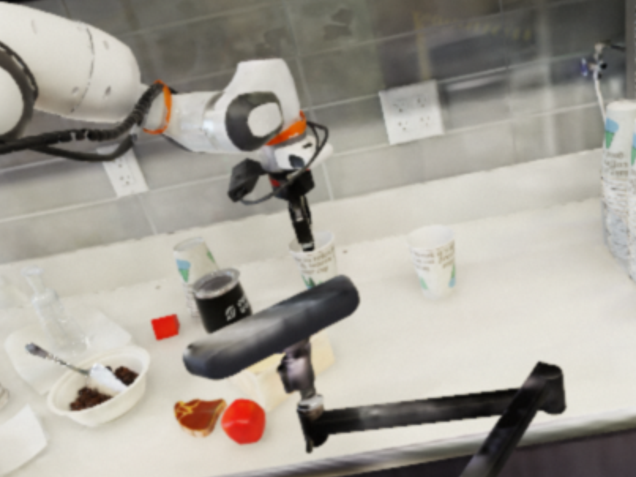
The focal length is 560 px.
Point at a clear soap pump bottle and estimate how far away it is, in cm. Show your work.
Pixel: (60, 318)
Opposite edges: (51, 306), (74, 355)
Size in pixels = √((74 − 51)² + (355 − 306)²) = 54 px
Real size ≈ 10.5 cm
Distance from the camera = focal length × real size / size in pixels = 560 × 10.5 / 54 = 108.9 cm
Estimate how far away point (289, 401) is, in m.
0.842
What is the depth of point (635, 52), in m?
1.017
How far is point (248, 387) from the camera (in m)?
0.849
